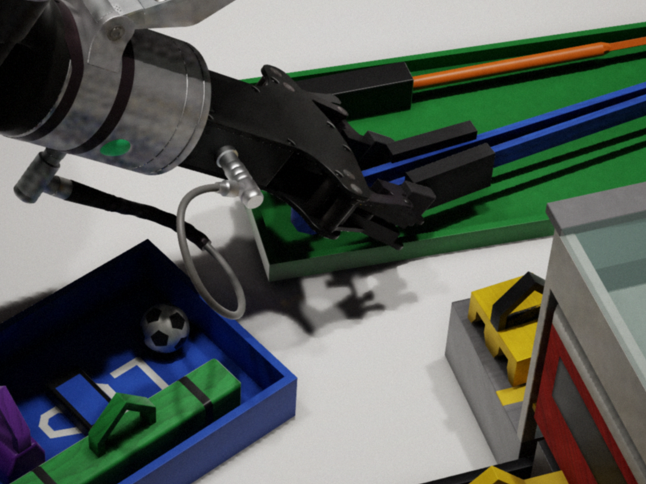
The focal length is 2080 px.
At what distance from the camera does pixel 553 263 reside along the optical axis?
2.542 ft

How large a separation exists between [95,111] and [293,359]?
0.590 ft

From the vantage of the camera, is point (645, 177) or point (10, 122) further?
point (645, 177)

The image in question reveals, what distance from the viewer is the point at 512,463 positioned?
85.4 centimetres

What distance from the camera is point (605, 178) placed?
3.300 feet

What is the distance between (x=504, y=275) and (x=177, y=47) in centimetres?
21.5

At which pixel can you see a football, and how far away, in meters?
(167, 333), 0.904 meters

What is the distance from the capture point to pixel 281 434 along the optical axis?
0.90m

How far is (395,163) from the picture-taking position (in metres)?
0.96

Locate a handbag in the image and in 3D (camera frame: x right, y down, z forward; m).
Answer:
(8, 436), at (-0.130, 0.081, 0.861)

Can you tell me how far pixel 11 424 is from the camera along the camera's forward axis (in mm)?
848

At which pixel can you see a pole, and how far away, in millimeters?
[380,88], 1015 millimeters

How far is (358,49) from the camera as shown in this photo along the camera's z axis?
1.07 meters

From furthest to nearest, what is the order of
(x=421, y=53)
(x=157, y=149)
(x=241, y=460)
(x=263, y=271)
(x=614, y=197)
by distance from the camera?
1. (x=421, y=53)
2. (x=263, y=271)
3. (x=241, y=460)
4. (x=157, y=149)
5. (x=614, y=197)

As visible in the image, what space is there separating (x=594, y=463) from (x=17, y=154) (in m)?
0.36

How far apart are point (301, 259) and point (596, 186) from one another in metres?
0.15

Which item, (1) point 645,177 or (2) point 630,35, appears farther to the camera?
(2) point 630,35

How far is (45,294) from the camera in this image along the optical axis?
3.101ft

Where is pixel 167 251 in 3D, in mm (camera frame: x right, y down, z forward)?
(-72, 4, 967)

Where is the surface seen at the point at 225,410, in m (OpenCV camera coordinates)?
(-0.042, 0.072, 0.890)
